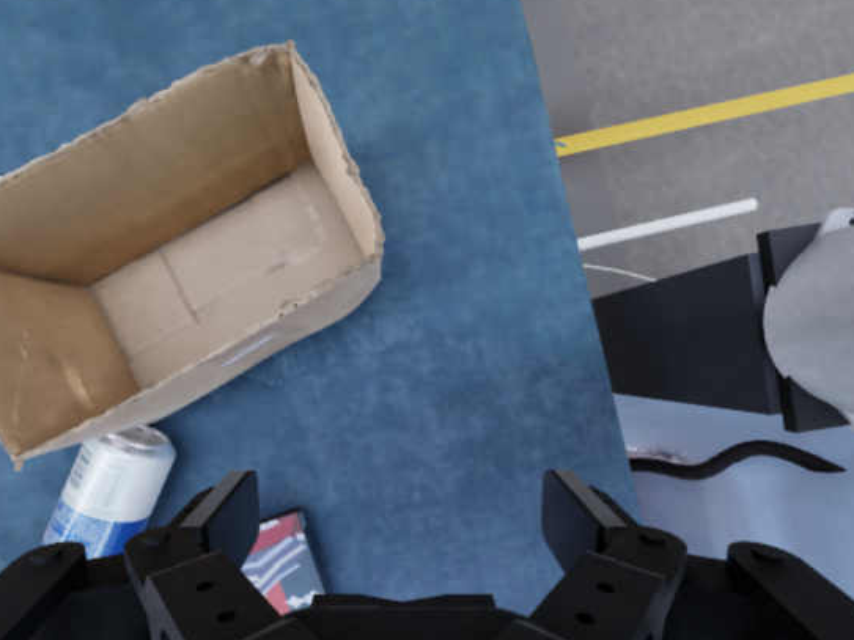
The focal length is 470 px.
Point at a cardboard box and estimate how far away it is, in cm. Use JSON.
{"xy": [132, 233], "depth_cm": 34.7}
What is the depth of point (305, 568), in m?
0.382
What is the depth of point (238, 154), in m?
0.327
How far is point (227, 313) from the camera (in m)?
0.393
